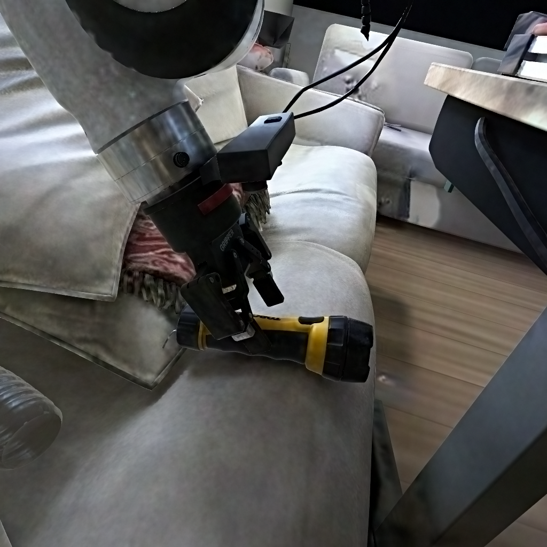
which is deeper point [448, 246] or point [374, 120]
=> point [448, 246]
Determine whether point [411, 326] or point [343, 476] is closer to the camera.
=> point [343, 476]
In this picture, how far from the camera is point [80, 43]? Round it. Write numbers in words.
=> twenty-four centimetres
